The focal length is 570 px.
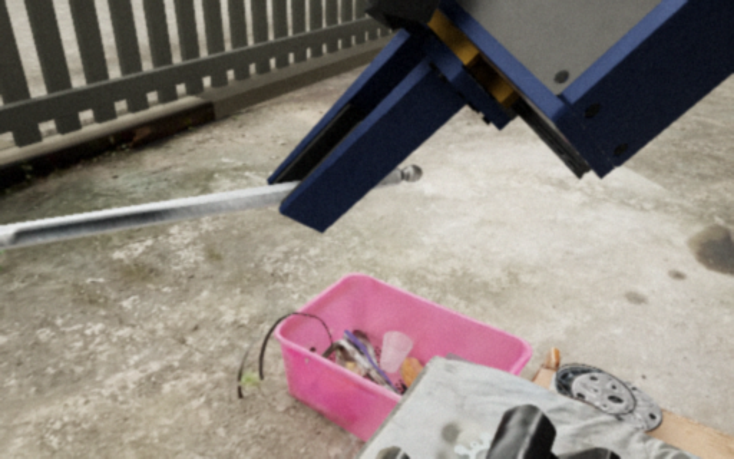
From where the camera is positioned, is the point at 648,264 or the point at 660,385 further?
the point at 648,264

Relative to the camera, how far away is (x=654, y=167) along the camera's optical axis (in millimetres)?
1712

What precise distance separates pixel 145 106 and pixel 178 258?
33.37 inches

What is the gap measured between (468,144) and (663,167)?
0.582 meters

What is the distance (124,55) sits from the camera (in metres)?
1.735

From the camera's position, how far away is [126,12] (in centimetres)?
170.4

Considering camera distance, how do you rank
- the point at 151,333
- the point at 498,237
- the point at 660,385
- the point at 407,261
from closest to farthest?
the point at 660,385
the point at 151,333
the point at 407,261
the point at 498,237

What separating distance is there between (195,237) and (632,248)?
98.4 centimetres

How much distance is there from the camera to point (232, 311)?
105.6 cm

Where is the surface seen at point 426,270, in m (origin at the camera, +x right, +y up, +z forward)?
(0.124, -0.085, 1.192)

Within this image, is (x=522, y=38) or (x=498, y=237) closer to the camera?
(x=522, y=38)

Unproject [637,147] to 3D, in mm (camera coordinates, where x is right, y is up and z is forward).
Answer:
(88, 27, 187)

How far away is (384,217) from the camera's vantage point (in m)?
1.396

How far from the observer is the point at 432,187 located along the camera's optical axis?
1554 mm

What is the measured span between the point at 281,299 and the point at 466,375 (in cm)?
58.0

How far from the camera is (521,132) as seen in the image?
1958 millimetres

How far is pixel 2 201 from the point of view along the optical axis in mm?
1427
